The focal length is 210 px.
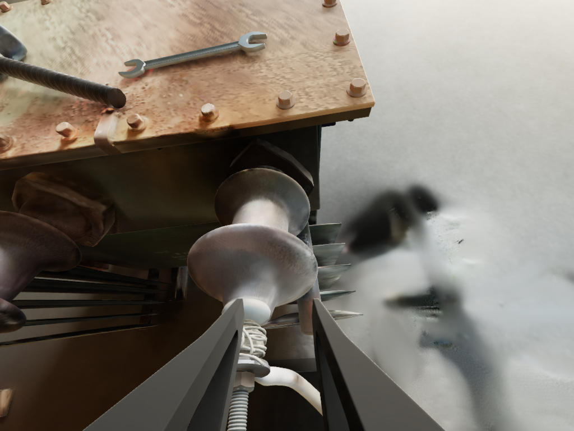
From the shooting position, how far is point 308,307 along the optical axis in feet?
1.37

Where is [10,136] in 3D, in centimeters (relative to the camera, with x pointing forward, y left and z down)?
(28.6, 37.4, -10.6)

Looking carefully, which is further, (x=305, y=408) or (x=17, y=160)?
(x=305, y=408)

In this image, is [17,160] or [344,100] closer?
[344,100]

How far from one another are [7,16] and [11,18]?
0.02m

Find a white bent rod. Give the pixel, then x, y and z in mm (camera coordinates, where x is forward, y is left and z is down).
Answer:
[289,380], at (193, -2, 150)

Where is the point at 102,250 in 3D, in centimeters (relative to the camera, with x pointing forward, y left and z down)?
(77.7, 67.7, 12.9)

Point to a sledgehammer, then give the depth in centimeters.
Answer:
[7,59], 29.8 centimeters

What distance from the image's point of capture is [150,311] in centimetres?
106.0

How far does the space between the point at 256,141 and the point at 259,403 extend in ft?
3.10

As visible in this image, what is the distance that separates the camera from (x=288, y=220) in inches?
11.11

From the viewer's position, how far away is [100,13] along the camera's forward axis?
393mm

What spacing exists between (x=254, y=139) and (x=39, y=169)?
35.6 centimetres

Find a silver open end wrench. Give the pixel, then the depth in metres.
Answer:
(256, 47), 0.290 metres

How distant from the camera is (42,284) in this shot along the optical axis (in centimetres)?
61.0

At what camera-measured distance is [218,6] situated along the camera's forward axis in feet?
1.18

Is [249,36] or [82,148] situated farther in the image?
[249,36]

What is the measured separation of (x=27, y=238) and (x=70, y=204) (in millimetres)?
78

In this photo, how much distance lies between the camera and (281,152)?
12.54 inches

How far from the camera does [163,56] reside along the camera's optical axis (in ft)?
1.05
